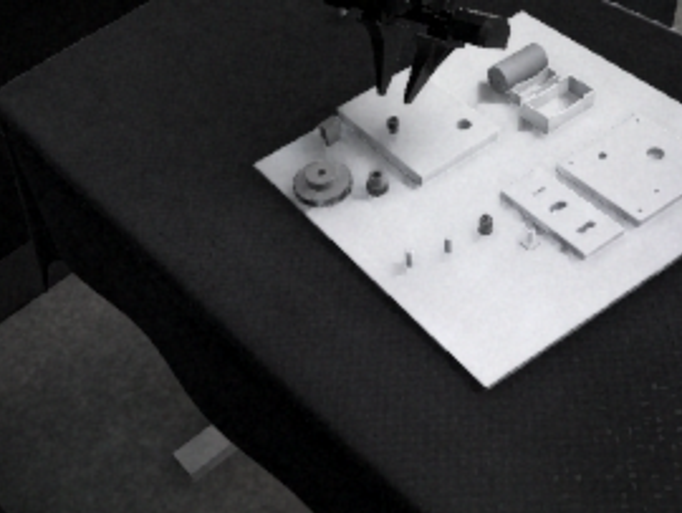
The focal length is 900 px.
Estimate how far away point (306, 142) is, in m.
0.99
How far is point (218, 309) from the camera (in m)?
0.87
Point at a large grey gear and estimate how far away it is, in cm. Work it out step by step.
Position in the image: (334, 185)
Opposite edges: (293, 183), (353, 183)
Apparent size = 353 - 293 = 60 px
Actual size ≈ 6.3 cm
Distance = focal length × actual size / apparent size = 900 × 6.3 / 60 = 94.5 cm
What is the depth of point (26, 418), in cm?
184.5
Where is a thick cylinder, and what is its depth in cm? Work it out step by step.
Position in the image: (531, 56)
Opposite edges: (490, 83), (545, 52)
Apparent size = √((545 - 490)² + (83 - 52)²) = 63 px
Actual size ≈ 6.5 cm
Distance = focal length × actual size / apparent size = 900 × 6.5 / 63 = 92.9 cm
